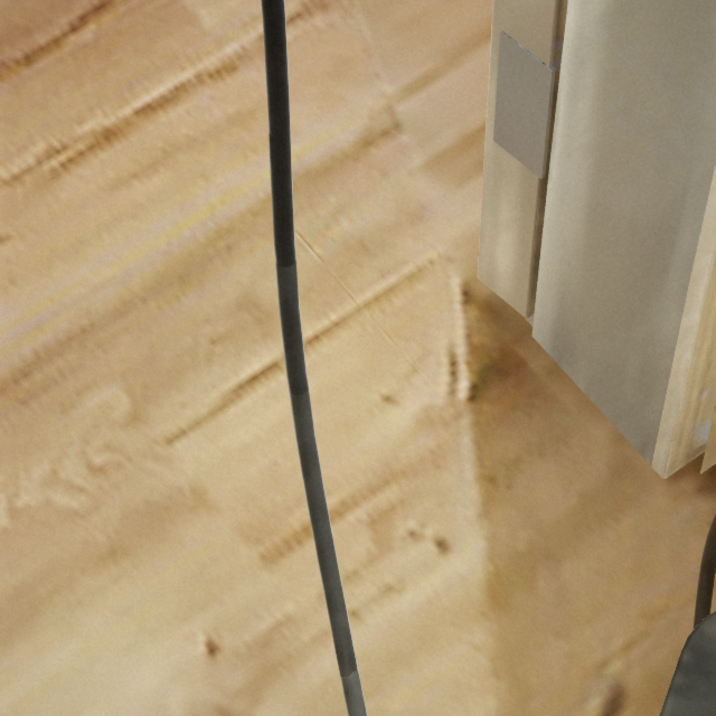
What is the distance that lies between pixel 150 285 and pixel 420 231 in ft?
0.580

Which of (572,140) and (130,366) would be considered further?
(130,366)

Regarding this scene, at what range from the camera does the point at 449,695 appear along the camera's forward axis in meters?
1.409

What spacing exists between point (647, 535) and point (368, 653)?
0.183 meters

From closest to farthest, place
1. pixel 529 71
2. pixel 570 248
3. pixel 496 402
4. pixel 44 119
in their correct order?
1. pixel 529 71
2. pixel 570 248
3. pixel 496 402
4. pixel 44 119

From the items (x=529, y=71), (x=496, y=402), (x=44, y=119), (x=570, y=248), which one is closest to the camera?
(x=529, y=71)

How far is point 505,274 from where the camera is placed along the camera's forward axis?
149.2 cm

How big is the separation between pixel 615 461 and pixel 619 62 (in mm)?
334

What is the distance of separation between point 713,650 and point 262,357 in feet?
2.938

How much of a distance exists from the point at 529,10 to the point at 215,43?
42.6cm

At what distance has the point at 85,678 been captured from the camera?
1418 mm

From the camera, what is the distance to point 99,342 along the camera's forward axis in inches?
60.23

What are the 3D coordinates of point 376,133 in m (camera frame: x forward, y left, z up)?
(1.606, -0.012, 0.148)

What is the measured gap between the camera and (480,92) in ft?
5.321

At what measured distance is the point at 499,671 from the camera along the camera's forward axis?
141.6cm

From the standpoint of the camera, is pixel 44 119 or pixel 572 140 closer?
pixel 572 140

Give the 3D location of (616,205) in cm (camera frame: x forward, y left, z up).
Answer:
(131.9, -14.0, 8.3)

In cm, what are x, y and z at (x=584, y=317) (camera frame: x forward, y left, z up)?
(144.1, -13.4, 2.4)

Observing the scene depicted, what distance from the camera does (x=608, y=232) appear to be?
1.348 metres

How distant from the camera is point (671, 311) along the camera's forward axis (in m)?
1.335

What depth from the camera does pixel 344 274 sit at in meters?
1.552

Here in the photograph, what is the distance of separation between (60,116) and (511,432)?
1.237ft

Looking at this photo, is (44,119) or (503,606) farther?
(44,119)
